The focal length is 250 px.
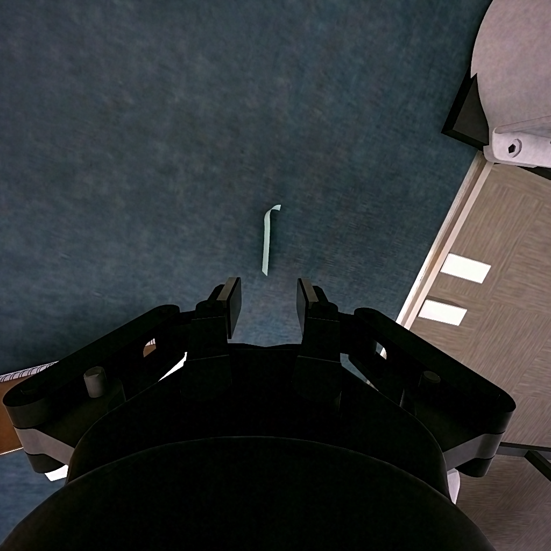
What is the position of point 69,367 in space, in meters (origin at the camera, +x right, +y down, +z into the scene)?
(-0.061, 0.027, 0.074)

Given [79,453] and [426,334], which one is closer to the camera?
[79,453]

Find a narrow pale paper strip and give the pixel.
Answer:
[264,269]

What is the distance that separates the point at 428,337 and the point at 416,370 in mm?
1437

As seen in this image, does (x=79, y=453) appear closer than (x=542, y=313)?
Yes

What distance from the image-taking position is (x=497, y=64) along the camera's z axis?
0.692 feet

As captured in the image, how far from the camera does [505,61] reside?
8.12 inches

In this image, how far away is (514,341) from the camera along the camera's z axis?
4.488 ft

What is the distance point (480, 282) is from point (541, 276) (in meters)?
1.376

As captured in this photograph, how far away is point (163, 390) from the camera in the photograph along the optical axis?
68 mm

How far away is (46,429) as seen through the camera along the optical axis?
2.50 inches

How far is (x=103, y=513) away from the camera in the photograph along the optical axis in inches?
0.90

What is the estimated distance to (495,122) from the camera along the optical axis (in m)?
0.235

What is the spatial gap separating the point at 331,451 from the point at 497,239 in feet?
5.015

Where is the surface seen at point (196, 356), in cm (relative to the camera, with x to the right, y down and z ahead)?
(-2.3, 2.3, 7.2)

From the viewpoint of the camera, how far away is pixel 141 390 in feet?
0.308

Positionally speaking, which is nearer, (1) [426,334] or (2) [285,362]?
(2) [285,362]

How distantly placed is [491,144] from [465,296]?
4.075ft
